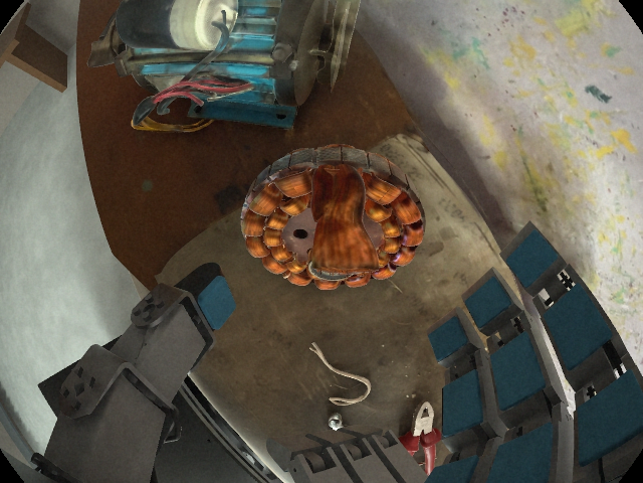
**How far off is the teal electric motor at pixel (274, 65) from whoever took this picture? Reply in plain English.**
Its depth is about 135 mm.

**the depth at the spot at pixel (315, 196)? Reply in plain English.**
Somewhere near 125 mm.

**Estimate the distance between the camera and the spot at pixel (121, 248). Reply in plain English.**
About 240 mm.

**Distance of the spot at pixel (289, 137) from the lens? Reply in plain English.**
About 247 mm from the camera.

